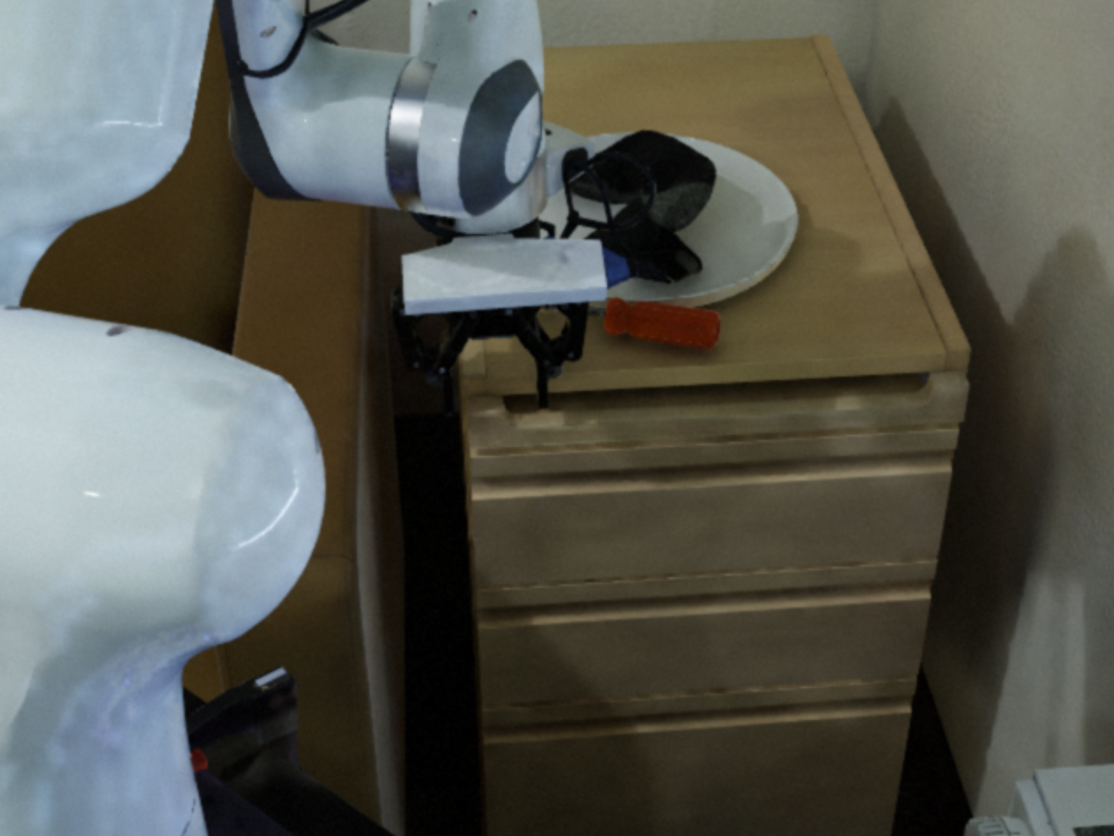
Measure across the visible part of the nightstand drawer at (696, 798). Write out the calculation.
Actual span ~ 38.2 cm
Endpoints: (486, 813), (899, 784)
Span in pixels = sqrt((899 - 486)**2 + (813 - 784)**2) = 414 px
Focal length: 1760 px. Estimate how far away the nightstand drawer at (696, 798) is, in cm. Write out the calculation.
Depth = focal length * actual span / span in pixels = 1760 * 38.2 / 414 = 162.4 cm
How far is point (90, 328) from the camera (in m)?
0.598
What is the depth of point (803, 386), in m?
1.385
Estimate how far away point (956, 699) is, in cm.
179.4
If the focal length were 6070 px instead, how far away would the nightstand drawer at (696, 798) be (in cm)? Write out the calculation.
Depth = focal length * actual span / span in pixels = 6070 * 38.2 / 414 = 560.1 cm
